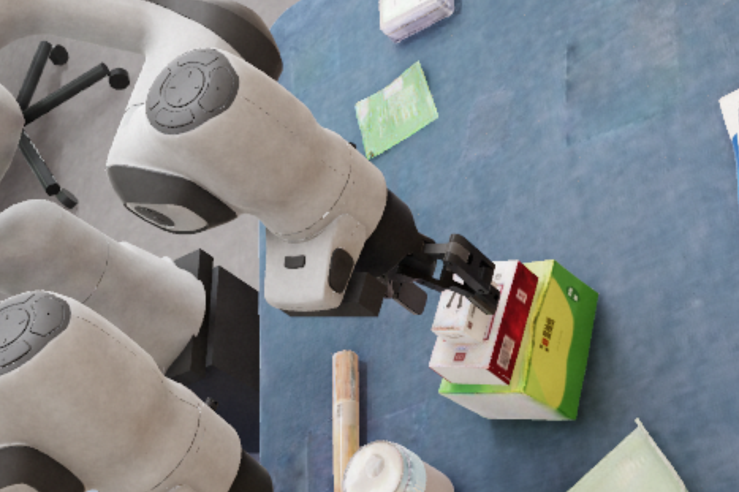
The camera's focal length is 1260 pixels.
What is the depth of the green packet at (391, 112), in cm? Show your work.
Physical span ≈ 9.8 cm
Edge pixels: (360, 132), (428, 89)
Span in pixels = √((428 - 360)² + (132 - 89)²) = 80 px
Distance = focal length × physical span / span in pixels = 1260 × 9.8 / 80 = 154.3 cm
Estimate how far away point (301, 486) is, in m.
1.298
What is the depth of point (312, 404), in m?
1.339
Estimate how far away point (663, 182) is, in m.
1.193
